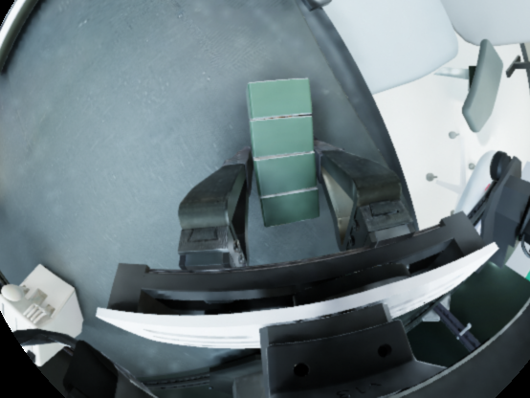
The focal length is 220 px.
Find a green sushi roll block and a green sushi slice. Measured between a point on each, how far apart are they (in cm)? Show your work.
Green sushi roll block: at (278, 208), depth ≈ 13.1 cm
Green sushi slice: at (275, 182), depth ≈ 12.7 cm
Offset across the image ≈ 1.6 cm
Depth offset = 13.1 - 12.7 = 0.4 cm
Total distance = √(offset across the image² + depth offset²) = √(1.6² + 0.4²) = 1.6 cm
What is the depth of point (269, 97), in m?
0.116
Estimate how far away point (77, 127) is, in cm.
13.6
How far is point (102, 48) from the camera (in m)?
0.124
